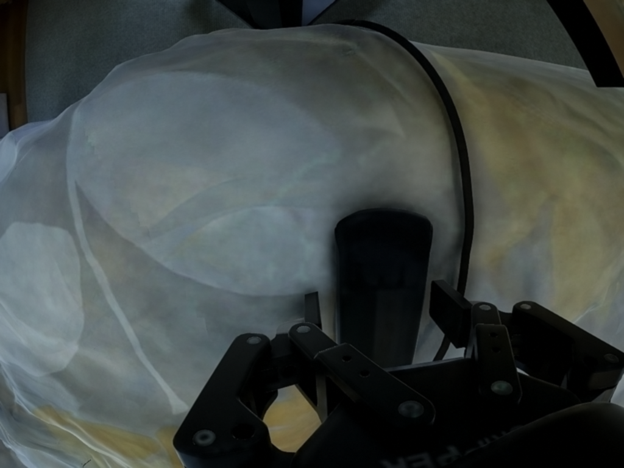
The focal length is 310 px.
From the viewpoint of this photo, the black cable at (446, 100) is 0.141 m away.
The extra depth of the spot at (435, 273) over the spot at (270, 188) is 0.044 m.
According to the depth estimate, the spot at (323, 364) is 0.087 m from the camera.
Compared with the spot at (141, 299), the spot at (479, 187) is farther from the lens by 0.024 m.
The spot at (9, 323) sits 0.132 m from the camera.
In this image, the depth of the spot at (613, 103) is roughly 0.150 m.
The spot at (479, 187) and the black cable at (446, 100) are 0.053 m apart.
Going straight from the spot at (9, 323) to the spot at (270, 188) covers 0.202 m.
